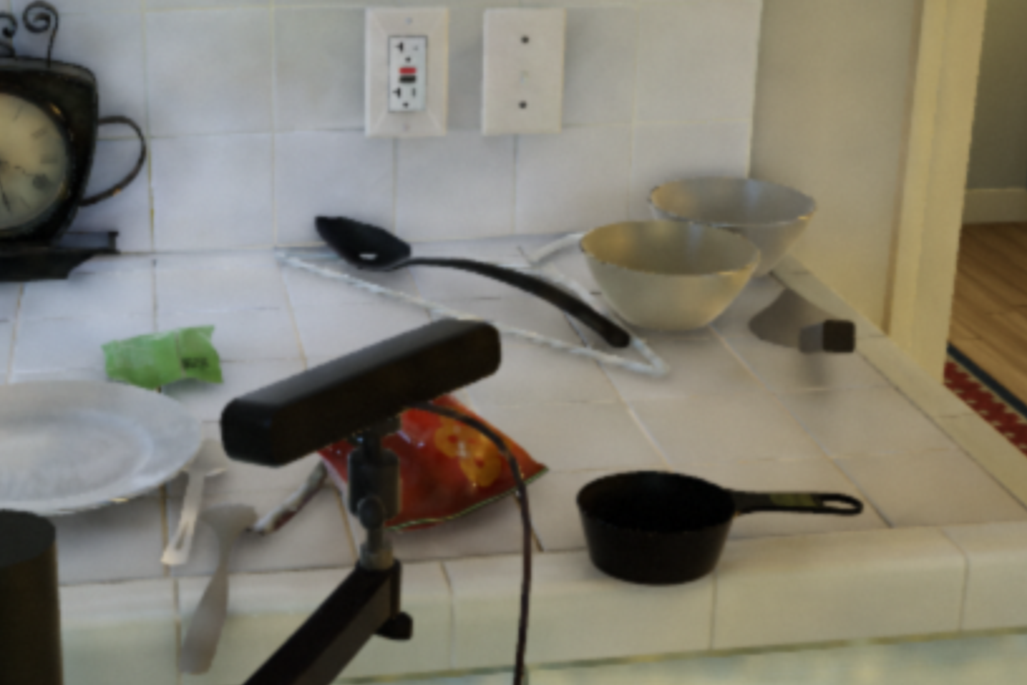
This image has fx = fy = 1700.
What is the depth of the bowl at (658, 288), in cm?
134.3
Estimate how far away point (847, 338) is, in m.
1.207
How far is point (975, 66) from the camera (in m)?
1.592
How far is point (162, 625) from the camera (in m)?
0.954
